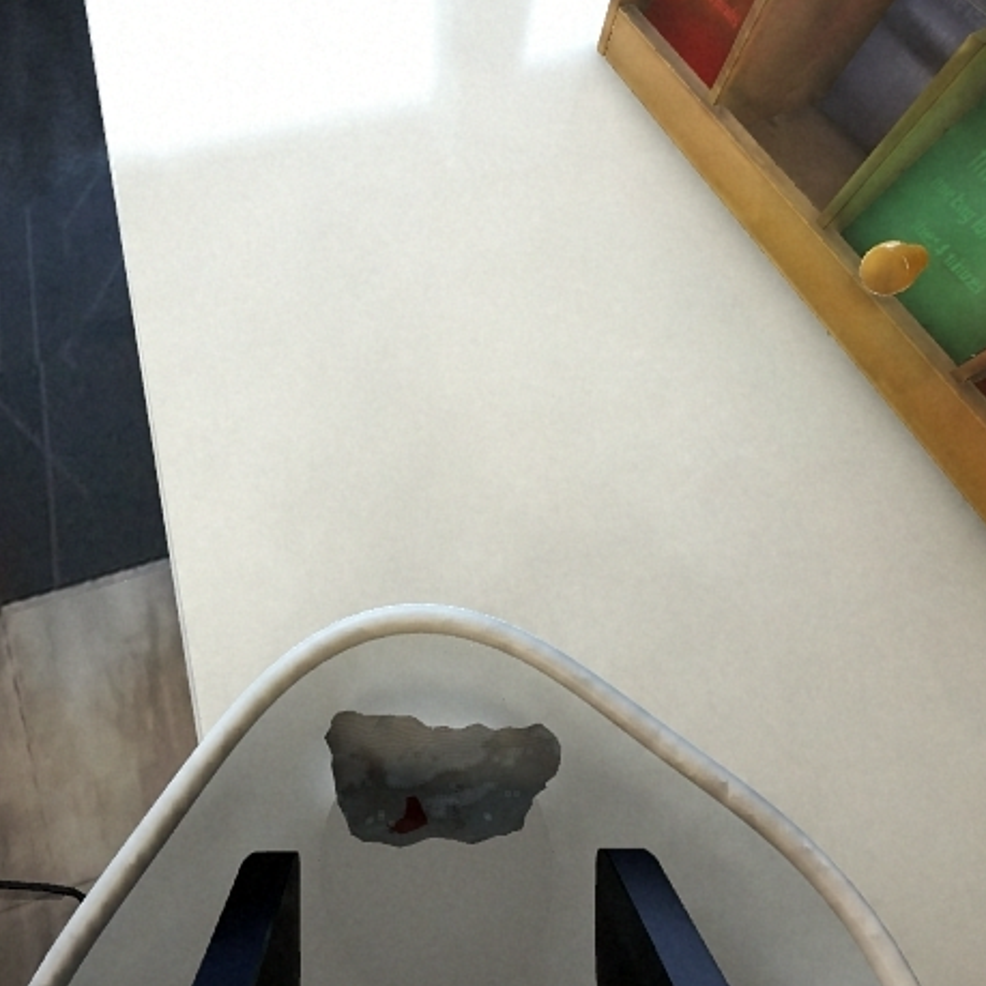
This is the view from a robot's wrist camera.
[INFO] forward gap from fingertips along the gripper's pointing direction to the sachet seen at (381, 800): 1.1 in
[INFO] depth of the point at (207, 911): 3.4 in
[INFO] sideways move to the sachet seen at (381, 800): 0.4 in left
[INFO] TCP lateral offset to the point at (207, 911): 1.4 in left
